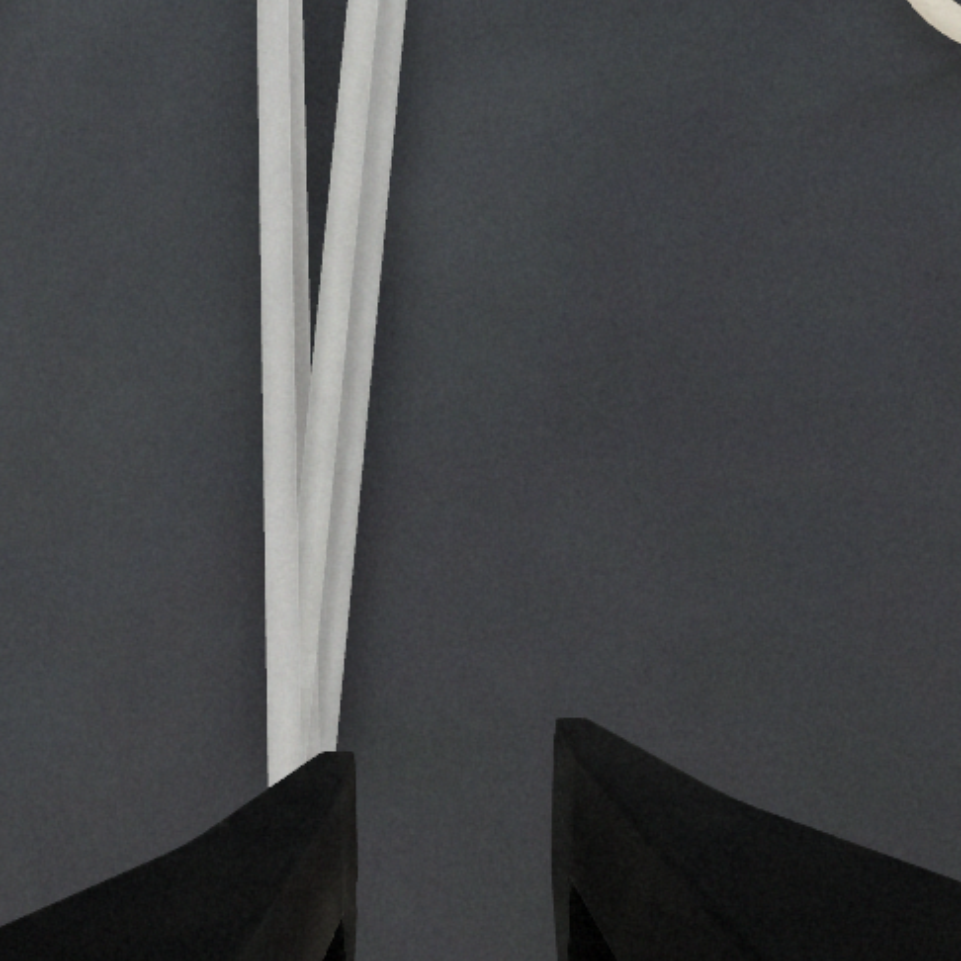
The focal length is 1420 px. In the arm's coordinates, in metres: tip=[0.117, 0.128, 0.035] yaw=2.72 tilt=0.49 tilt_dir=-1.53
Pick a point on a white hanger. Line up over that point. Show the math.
White hanger: pixel (311, 568)
Spot straight below the gripper: (603, 713)
Offset right in the image ≈ -0.042 m
Offset up in the image ≈ 0.022 m
Image right, in the arm's axes = (cos(yaw), sin(yaw)) = (cos(2.72), sin(2.72)) = (-0.912, 0.409)
Image up, in the arm's axes = (-sin(yaw), cos(yaw)) = (-0.409, -0.912)
Move = offset right × image right + offset up × image up = -0.042 × (-0.912, 0.409) + 0.022 × (-0.409, -0.912) = (0.029, -0.037) m
New position = tip + move = (0.117, 0.128) + (0.029, -0.037) = (0.146, 0.091) m
Length of the move = √(0.029² + (-0.037)²) = 0.047 m
Already lined up (within 0.02 m)? 0.047 ≥ 0.02, so no
